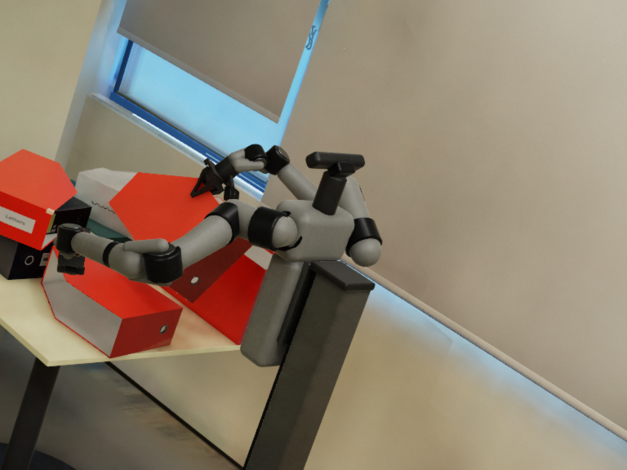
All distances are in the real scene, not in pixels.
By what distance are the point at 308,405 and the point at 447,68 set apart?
139.1 centimetres

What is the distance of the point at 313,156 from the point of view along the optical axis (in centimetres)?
352.2

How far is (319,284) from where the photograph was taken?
3560 mm

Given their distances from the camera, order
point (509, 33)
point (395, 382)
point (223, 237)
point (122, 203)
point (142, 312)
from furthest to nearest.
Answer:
1. point (395, 382)
2. point (509, 33)
3. point (122, 203)
4. point (142, 312)
5. point (223, 237)

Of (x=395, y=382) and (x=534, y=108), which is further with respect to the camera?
(x=395, y=382)

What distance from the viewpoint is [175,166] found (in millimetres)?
5367

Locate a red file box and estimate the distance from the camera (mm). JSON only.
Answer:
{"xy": [26, 215], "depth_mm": 3990}

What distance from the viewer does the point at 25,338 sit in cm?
376.3

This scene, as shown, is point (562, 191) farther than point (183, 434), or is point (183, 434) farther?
point (183, 434)

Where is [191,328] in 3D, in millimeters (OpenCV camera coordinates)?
(-341, 261, 4174)

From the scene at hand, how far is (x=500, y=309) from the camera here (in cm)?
445.2

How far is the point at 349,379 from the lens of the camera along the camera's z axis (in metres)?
4.88

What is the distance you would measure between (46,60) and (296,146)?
0.86m

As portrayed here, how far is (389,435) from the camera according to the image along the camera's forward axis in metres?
4.78

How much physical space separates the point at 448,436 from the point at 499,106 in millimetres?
1030

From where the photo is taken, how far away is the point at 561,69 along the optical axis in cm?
430.8

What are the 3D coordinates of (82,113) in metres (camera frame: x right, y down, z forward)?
(-0.879, -0.465, 5.681)

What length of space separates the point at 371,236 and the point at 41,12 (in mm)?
1584
